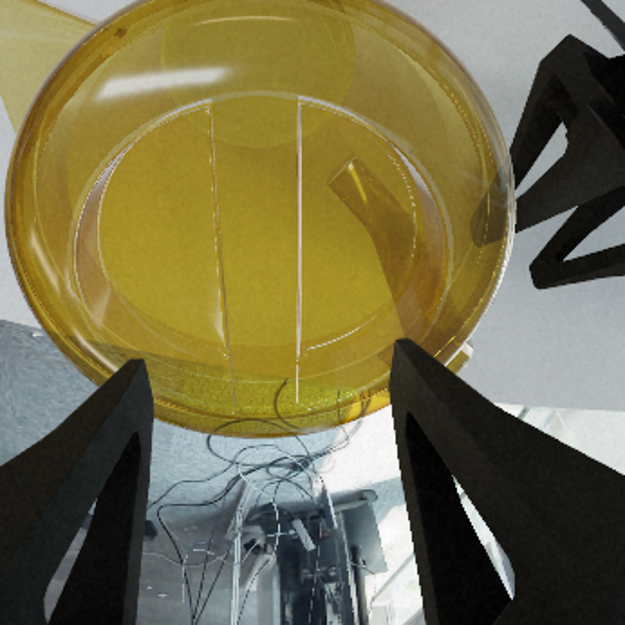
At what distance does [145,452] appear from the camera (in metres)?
0.107

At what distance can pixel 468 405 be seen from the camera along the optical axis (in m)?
0.081

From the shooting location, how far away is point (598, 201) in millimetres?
232

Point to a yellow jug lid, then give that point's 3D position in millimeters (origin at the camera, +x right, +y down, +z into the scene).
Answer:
(210,226), at (-29, -24, 158)

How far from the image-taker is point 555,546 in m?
0.051

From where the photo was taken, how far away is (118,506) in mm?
97

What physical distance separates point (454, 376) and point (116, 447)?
2.21 inches

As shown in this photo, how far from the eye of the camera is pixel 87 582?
89 millimetres

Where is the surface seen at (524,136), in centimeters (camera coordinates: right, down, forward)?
(8.4, -6.6, 20.5)

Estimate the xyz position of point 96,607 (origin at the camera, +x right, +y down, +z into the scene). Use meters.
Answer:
(-0.036, 0.053, 0.087)

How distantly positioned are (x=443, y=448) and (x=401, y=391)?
0.025 meters

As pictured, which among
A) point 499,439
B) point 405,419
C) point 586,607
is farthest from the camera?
point 405,419

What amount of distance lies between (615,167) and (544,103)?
2.07 inches

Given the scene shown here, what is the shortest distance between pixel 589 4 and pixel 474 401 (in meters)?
0.170

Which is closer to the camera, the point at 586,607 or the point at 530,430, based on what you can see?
the point at 586,607

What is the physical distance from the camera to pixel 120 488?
9.9 cm

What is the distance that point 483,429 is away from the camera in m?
0.074
